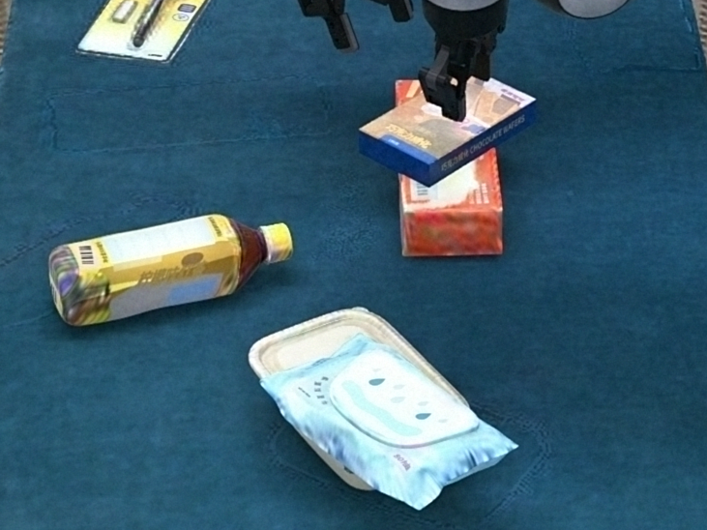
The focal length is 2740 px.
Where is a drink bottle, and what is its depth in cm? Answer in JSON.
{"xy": [105, 263], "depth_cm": 236.8}
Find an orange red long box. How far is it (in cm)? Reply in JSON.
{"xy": [433, 228], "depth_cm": 247.5}
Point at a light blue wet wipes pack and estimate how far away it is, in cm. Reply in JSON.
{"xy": [381, 402], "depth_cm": 217.2}
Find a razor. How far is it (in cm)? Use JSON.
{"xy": [142, 14], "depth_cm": 283.3}
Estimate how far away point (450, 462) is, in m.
2.130
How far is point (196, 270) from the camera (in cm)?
239.4
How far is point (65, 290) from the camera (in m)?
2.359
